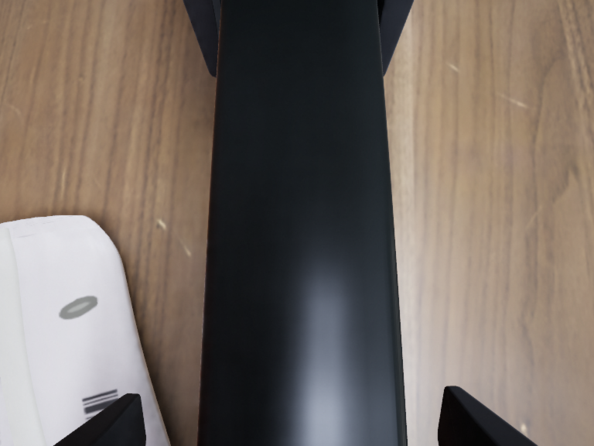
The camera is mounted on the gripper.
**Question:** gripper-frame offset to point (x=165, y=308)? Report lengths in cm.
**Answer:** Move 6 centimetres to the left, 4 centimetres down and 11 centimetres forward.

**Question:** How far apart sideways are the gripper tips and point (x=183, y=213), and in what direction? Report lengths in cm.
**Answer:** 5 centimetres to the left, approximately.

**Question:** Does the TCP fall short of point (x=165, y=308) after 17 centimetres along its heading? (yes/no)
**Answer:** no

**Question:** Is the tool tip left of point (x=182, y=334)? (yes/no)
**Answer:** no

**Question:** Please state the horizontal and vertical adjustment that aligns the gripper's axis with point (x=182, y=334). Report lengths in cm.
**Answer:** The in-plane displacement from the gripper axis to point (x=182, y=334) amounts to 5 centimetres to the left and 5 centimetres down.

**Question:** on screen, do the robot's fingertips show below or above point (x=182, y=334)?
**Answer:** The robot's fingertips appear below point (x=182, y=334) in the photo.

